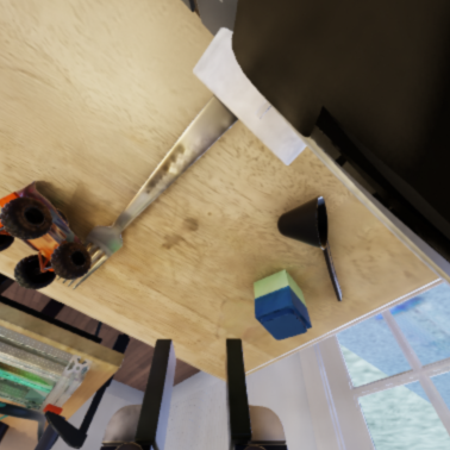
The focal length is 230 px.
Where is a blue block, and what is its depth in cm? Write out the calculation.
Location: (282, 310)
Opposite edges: (272, 291), (290, 336)
Size in the image = sqrt((290 - 272)^2 + (336 - 291)^2) = 48 px
Actual size ≈ 3.7 cm
Depth = focal length * actual size / size in the image = 230 * 3.7 / 48 = 17.7 cm
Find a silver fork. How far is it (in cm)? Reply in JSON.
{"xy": [180, 158], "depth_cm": 15.3}
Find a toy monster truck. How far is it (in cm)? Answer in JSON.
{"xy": [38, 233], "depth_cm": 15.2}
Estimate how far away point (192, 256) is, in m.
0.206
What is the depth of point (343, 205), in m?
0.164
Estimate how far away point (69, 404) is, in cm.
59.7
